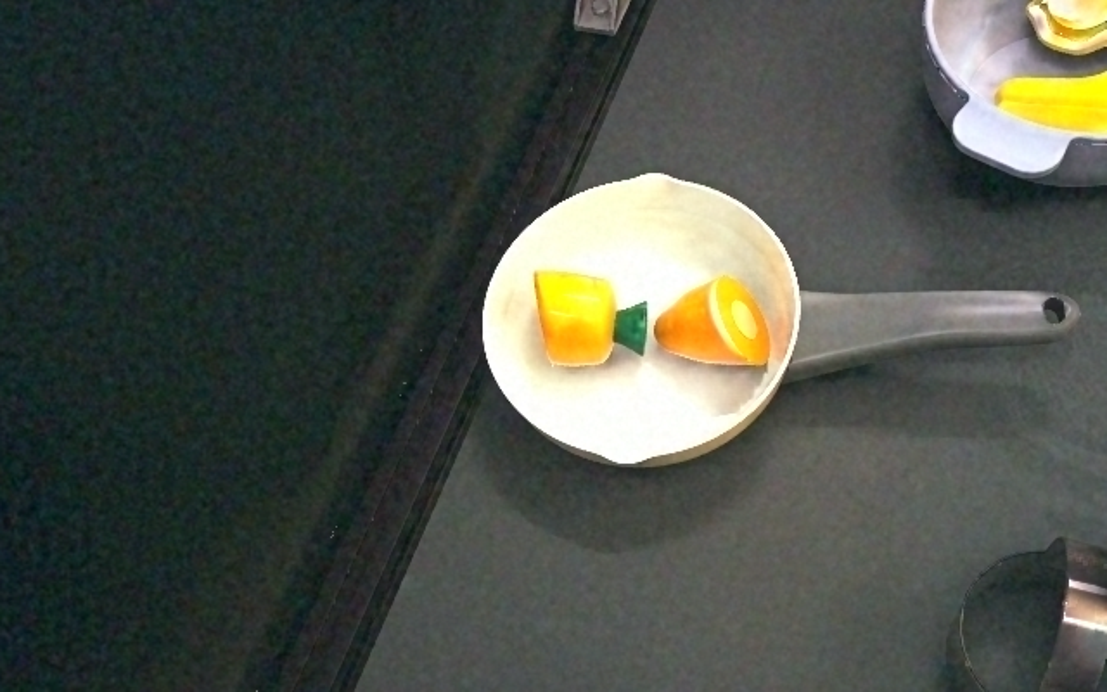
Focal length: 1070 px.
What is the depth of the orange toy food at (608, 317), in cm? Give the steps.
Physical size ≈ 4.0 cm
Opposite edges: (539, 317), (648, 317)
Size in pixels = 648 - 539 = 109 px
Distance = focal length * physical size / size in pixels = 1070 * 4.0 / 109 = 39.3 cm
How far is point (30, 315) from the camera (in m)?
0.234
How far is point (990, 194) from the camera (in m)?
0.425
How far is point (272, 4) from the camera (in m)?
0.286
